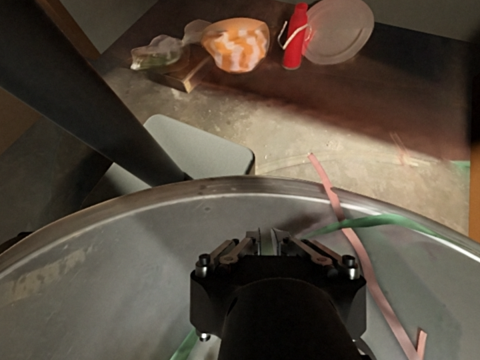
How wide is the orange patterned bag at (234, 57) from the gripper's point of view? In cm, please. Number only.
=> 46.1
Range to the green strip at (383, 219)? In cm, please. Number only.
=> 23.9
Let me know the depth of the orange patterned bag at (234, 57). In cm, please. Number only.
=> 137.4
